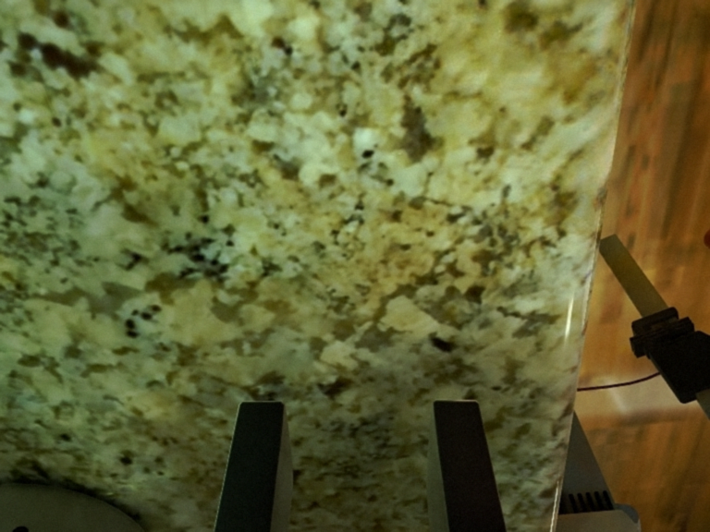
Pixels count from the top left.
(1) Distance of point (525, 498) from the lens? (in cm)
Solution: Looks like 31.4cm.
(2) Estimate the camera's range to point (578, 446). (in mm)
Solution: Roughly 456mm from the viewpoint.
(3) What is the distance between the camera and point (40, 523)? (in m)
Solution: 0.278m, roughly.
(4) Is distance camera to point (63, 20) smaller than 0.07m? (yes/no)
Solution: No
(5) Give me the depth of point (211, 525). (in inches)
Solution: It's roughly 12.7in from the lens.
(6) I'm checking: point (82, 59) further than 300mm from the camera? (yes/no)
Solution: No
